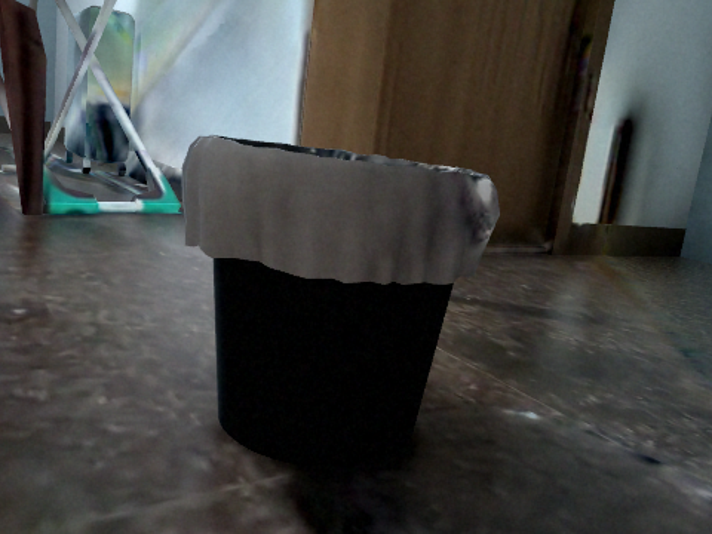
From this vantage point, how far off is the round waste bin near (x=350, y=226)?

About 41.6 centimeters.

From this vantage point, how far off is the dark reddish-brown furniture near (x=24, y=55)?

About 131.2 centimeters.

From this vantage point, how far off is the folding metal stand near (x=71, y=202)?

About 144.5 centimeters.

